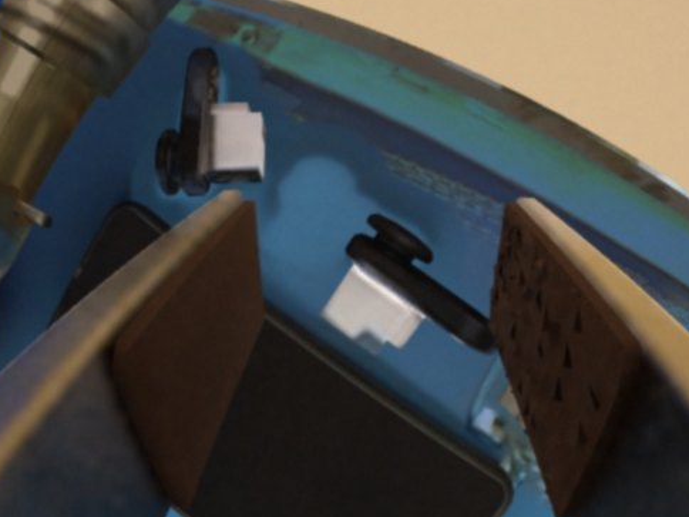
* **excess range of the spot at pixel column 393, row 412 relative to the spot at pixel column 591, row 60:** 36 millimeters
* **the spot at pixel column 456, row 507–the spot at pixel column 591, row 60 distance:** 131 millimeters
* **the spot at pixel column 551, row 316 camera depth:** 55 millimeters
